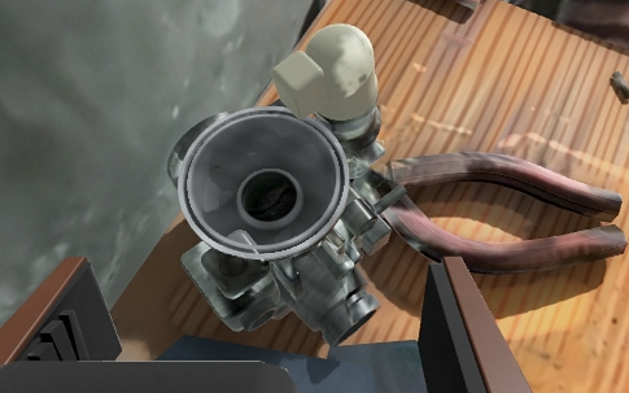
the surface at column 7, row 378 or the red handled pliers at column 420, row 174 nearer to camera the surface at column 7, row 378
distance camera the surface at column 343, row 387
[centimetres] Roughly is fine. 17 cm
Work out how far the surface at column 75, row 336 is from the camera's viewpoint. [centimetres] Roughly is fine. 9 cm
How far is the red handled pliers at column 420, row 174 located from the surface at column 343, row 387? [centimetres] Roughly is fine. 10 cm
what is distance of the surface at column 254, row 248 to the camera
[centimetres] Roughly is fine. 14 cm
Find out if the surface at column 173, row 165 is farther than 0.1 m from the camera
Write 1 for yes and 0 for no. 1
